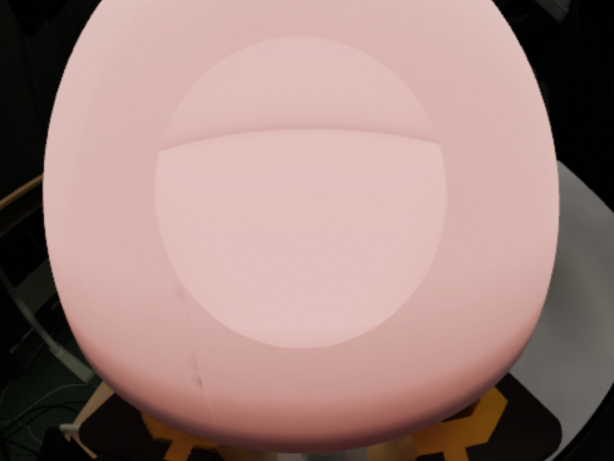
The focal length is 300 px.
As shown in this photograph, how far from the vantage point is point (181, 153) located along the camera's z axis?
0.068m

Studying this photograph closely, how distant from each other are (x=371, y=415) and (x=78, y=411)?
4.433 feet

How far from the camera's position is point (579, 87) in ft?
3.247

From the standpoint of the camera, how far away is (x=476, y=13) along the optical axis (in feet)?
0.058

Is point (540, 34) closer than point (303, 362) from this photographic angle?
No

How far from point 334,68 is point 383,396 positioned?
0.086m

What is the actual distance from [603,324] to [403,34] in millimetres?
295

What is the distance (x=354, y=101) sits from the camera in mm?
87

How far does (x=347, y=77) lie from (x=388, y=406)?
0.281 ft

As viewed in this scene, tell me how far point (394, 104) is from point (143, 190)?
81 millimetres

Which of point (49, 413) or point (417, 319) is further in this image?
point (49, 413)

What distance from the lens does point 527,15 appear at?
0.526 ft

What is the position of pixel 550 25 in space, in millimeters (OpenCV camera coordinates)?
(213, -185, 164)

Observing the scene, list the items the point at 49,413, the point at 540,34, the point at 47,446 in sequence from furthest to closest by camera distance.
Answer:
the point at 49,413
the point at 540,34
the point at 47,446

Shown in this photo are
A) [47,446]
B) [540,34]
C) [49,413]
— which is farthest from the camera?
[49,413]

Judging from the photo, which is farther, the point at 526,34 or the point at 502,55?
the point at 526,34

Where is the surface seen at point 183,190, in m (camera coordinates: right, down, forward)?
(-0.018, -0.006, 0.042)

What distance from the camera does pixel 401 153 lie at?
0.062m

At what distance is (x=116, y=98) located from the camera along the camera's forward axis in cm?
1.6

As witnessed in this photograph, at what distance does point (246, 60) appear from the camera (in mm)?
76

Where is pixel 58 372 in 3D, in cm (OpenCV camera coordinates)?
(-115.4, 63.4, 96.1)

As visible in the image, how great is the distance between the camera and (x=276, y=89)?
86 mm
